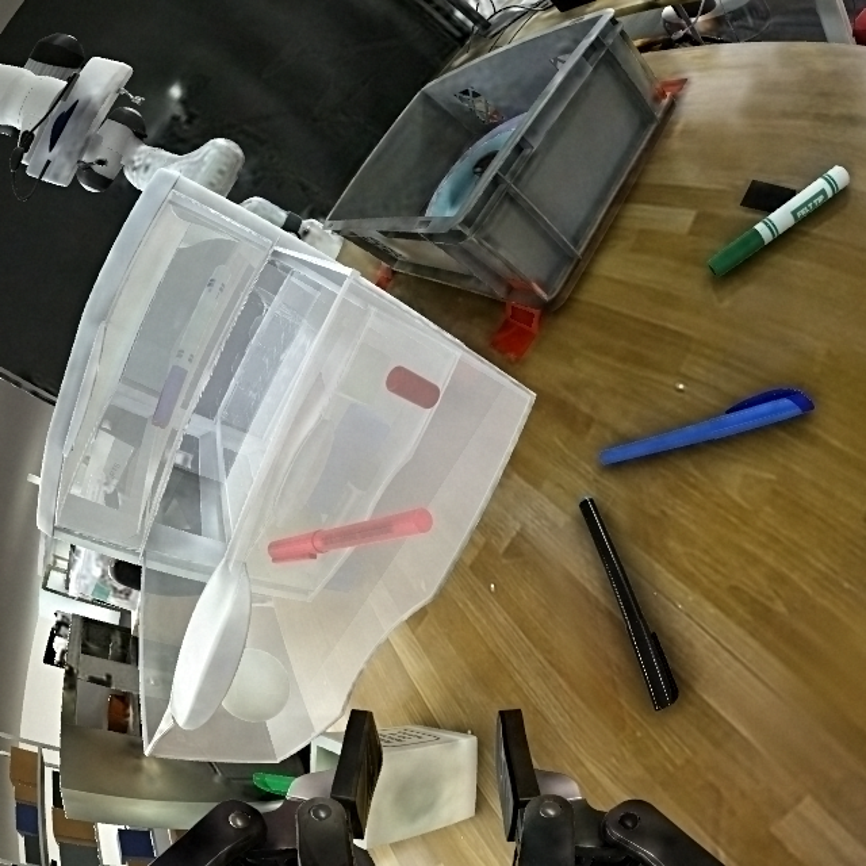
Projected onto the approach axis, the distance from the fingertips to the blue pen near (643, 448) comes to 13.1 centimeters.
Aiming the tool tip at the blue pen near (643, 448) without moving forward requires 12.4 centimeters right and 7.5 centimeters up.
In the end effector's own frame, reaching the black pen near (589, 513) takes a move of 9.4 centimeters right, 3.4 centimeters up and 13.9 centimeters forward.
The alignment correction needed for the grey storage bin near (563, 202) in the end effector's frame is 10.4 centimeters right and 26.5 centimeters up.
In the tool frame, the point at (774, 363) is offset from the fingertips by 19.7 centimeters right, 12.9 centimeters up and 9.2 centimeters forward.
